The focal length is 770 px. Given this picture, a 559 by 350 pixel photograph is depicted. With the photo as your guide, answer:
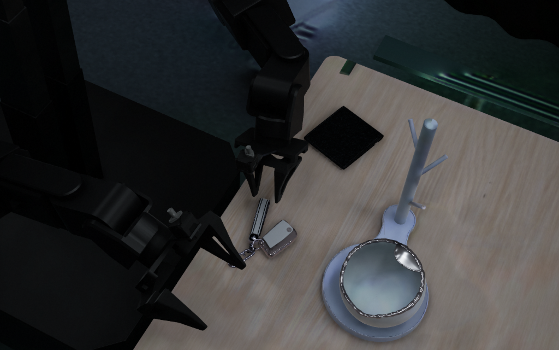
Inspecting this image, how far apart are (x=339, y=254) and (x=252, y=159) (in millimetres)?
255

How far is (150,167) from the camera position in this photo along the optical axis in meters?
1.79

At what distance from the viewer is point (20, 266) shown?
63.59 inches

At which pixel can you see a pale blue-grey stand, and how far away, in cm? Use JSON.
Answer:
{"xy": [400, 221], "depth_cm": 130.4}

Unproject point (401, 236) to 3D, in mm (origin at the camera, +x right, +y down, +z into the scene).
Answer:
(204, 103, 1296)

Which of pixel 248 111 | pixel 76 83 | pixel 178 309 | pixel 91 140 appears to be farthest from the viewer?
pixel 91 140

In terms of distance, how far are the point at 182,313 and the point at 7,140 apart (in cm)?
103.3

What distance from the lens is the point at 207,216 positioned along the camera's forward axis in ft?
3.31

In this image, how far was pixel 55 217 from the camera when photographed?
3.367ft

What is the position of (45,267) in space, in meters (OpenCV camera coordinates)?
(-0.490, 0.192, 1.618)

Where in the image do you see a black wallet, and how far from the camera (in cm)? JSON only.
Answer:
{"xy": [350, 130], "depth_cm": 142.6}

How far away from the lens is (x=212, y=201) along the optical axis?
1744 mm

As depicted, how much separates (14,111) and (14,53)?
0.17m

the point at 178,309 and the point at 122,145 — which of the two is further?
the point at 122,145

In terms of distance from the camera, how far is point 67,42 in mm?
1404

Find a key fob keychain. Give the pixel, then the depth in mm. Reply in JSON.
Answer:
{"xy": [278, 235], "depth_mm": 1281}

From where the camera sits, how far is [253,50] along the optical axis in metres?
1.26

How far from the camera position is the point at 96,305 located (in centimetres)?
157.4

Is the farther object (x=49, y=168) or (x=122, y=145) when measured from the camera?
(x=122, y=145)

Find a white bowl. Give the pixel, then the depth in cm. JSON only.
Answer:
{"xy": [378, 267], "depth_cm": 123.8}

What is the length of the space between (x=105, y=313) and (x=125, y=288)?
0.219 feet
